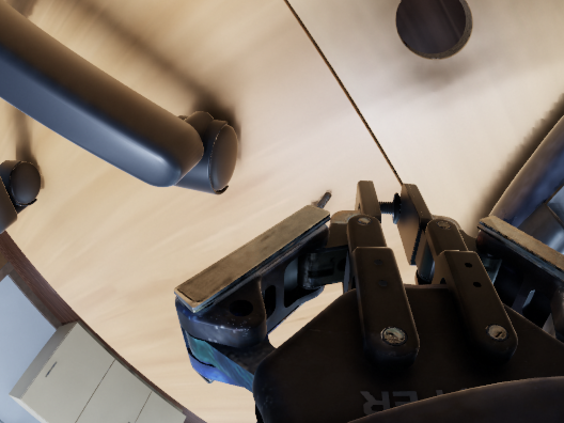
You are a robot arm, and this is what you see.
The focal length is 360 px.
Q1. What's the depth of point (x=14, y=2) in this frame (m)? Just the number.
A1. 0.275

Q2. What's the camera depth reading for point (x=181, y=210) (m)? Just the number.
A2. 0.354

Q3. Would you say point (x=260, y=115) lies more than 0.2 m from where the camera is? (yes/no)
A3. Yes.

